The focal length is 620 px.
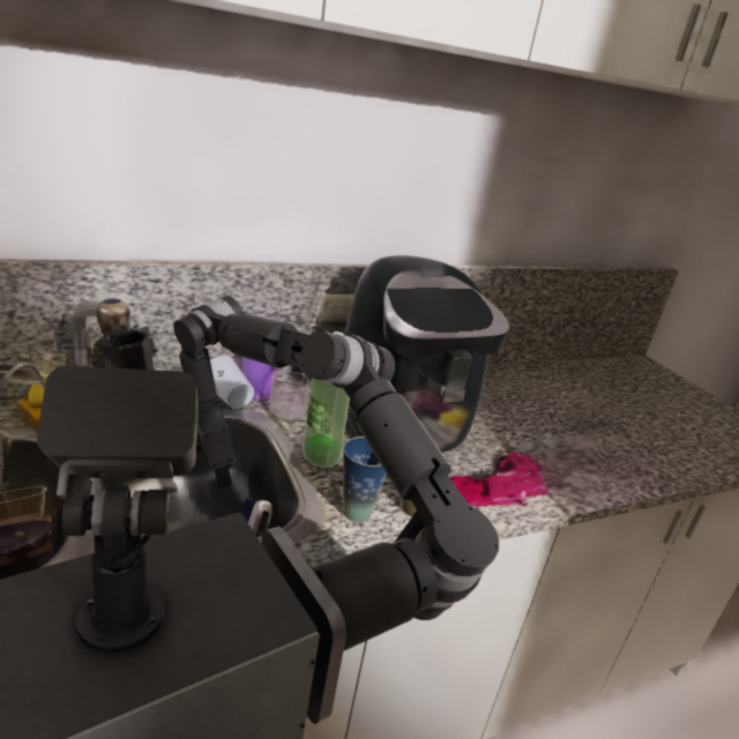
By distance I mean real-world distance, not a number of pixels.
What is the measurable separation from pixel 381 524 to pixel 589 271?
1.10 metres

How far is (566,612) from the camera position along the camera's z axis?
1.50 metres

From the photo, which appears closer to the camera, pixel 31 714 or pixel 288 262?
pixel 31 714

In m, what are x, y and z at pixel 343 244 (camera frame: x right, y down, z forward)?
(-0.063, -0.304, 1.491)

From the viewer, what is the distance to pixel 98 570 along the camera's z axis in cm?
47.1

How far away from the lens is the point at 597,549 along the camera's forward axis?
1417 millimetres

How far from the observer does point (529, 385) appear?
177.4cm

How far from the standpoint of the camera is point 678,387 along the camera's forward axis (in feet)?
6.31

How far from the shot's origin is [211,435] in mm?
1006

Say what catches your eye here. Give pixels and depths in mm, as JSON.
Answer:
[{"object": "metal tap spout", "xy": [109, 322], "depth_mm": 1071}, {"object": "pink cloth", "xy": [521, 471], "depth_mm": 1335}]

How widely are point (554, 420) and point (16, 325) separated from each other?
1.27 meters

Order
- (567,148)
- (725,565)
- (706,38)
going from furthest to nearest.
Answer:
1. (725,565)
2. (567,148)
3. (706,38)

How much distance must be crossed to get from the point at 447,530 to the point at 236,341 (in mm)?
411

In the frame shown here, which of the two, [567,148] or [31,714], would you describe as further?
[567,148]

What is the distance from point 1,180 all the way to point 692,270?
6.507ft

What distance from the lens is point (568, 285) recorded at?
1.83 metres

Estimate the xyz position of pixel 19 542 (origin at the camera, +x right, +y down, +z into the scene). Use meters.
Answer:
(-0.574, 0.283, 1.007)

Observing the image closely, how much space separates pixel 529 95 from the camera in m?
1.51
